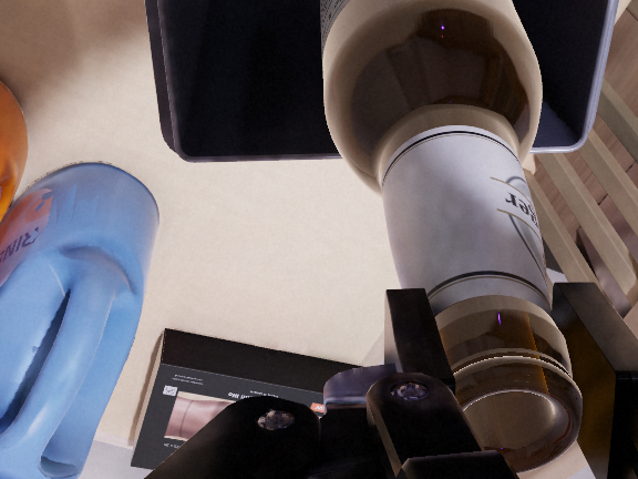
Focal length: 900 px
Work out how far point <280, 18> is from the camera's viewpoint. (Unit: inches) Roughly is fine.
Somewhere near 15 inches.

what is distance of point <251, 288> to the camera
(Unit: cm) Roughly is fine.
80 centimetres.

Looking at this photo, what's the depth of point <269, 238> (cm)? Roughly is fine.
That's 77 centimetres.

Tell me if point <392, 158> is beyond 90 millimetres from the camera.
yes

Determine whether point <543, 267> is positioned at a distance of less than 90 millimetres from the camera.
no

